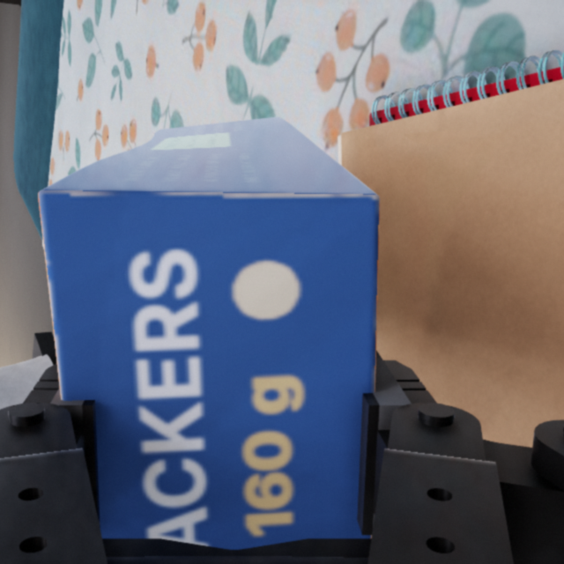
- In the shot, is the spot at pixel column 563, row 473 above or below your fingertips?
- Below.
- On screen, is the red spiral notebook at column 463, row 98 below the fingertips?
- No.
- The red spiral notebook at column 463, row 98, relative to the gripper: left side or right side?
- Right.
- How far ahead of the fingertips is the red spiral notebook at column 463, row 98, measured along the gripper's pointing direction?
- 15 centimetres.
